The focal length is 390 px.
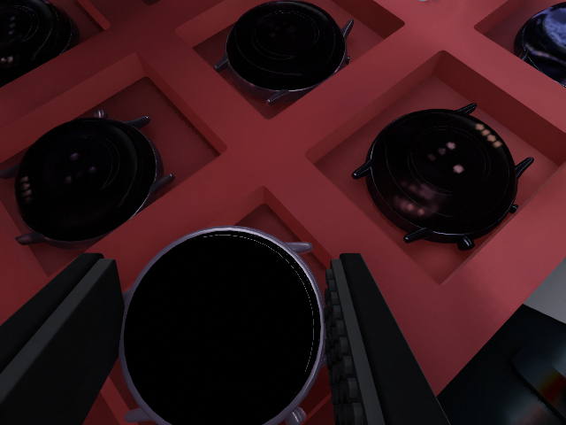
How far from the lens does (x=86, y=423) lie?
8.7cm

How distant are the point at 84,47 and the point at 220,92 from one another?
2.06 inches

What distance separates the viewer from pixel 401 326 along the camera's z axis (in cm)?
9.4

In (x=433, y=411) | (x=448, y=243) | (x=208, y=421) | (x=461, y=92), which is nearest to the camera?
(x=433, y=411)

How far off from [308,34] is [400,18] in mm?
33

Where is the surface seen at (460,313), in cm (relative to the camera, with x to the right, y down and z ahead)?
(4.3, 2.5, 9.4)

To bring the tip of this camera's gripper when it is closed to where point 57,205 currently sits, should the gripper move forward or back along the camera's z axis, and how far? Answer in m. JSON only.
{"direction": "forward", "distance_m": 0.025}

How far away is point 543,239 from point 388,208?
1.56 inches

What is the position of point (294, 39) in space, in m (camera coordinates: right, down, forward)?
(0.004, -0.059, 0.134)

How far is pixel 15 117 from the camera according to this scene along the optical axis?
122 millimetres

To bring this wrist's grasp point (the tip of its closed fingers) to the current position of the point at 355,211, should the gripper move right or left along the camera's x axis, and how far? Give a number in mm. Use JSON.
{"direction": "right", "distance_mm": 33}

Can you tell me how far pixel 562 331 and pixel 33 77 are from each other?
0.606ft

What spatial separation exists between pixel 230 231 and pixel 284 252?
1.4 cm

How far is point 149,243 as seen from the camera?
0.341 feet

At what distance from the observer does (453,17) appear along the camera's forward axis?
0.136 m

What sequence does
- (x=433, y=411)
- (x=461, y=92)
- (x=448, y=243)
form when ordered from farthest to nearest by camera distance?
(x=461, y=92) → (x=448, y=243) → (x=433, y=411)

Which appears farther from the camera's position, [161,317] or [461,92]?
[461,92]

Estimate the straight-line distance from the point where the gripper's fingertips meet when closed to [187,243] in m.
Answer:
0.015

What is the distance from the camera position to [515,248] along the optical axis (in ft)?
0.330

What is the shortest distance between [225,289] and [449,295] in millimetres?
55

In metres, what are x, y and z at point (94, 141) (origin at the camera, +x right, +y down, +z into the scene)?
(-0.057, -0.022, 0.118)

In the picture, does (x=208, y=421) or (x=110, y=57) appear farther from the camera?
(x=110, y=57)

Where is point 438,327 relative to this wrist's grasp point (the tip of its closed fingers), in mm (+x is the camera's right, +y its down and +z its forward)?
(50, 9, 7)

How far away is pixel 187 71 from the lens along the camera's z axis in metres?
0.128

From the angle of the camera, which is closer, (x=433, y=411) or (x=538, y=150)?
(x=433, y=411)

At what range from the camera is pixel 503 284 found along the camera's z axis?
3.81 inches

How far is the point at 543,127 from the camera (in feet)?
0.389
